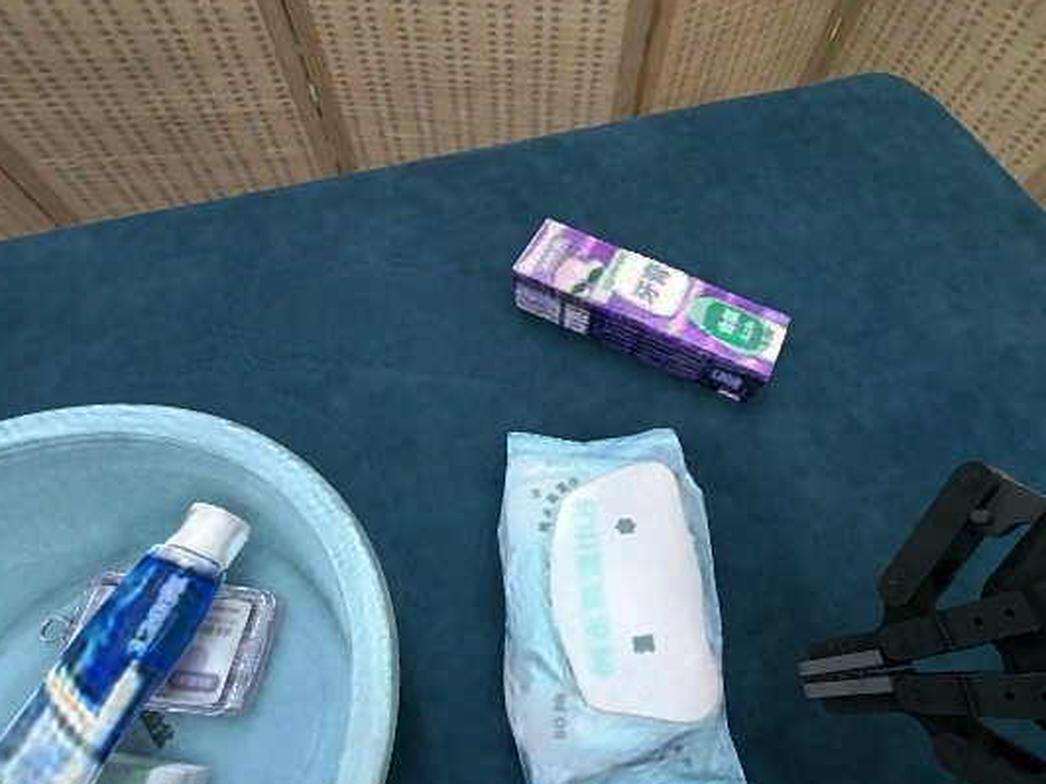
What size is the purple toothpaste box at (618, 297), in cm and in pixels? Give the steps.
True span ≈ 18.0 cm
Edges: (520, 257), (774, 363)
Span in the image = √((774 − 520)² + (363 − 257)²) = 275 px
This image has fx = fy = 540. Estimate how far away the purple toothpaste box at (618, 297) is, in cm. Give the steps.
Distance = focal length × true span ÷ span in the image = 540 × 18.0 ÷ 275 = 35.3 cm
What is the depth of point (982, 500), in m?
0.181
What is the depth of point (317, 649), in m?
0.286
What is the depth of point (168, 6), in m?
0.734
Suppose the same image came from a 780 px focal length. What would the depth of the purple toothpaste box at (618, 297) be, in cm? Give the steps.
Distance = focal length × true span ÷ span in the image = 780 × 18.0 ÷ 275 = 51.1 cm
